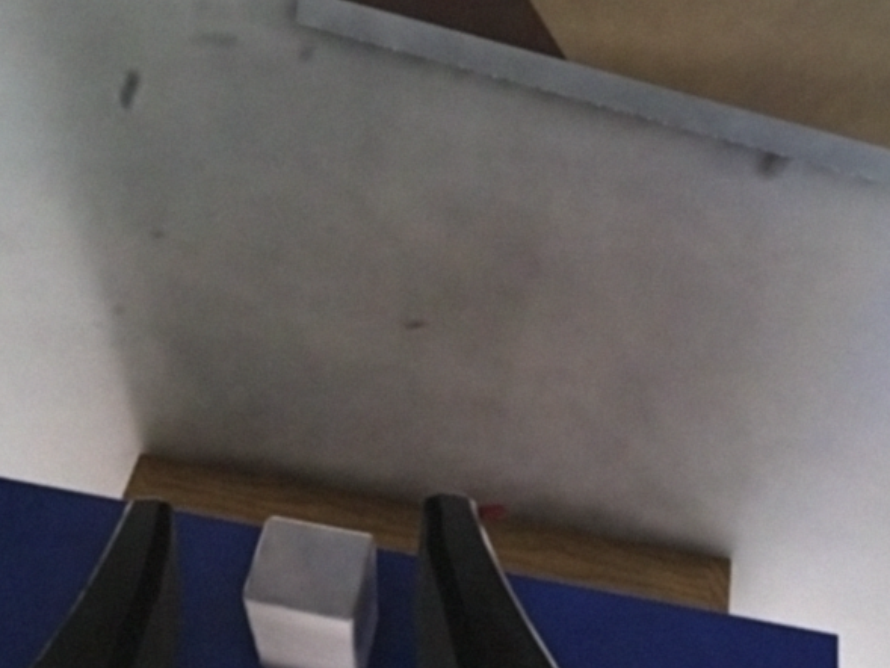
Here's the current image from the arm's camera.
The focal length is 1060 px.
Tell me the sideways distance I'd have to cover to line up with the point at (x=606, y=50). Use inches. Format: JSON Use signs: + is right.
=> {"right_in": 2}
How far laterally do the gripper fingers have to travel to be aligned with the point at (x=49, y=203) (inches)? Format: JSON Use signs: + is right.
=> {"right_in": -2}
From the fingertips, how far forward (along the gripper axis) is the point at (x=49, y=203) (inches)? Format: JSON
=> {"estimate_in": 4}
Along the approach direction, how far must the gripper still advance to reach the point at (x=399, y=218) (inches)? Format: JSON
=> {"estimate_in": 3}
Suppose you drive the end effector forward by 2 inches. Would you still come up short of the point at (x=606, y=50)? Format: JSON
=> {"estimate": true}
